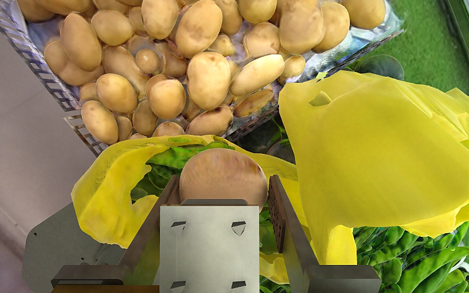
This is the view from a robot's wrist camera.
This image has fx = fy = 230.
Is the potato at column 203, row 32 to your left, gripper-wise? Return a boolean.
true
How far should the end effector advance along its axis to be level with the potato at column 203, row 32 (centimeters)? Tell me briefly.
Estimated 31.7 cm.
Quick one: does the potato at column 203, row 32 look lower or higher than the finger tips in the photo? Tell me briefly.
The potato at column 203, row 32 is higher in the photo.
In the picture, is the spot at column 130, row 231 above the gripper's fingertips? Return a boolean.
False.
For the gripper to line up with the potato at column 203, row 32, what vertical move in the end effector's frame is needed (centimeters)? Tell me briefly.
13.1 cm up in the wrist view.
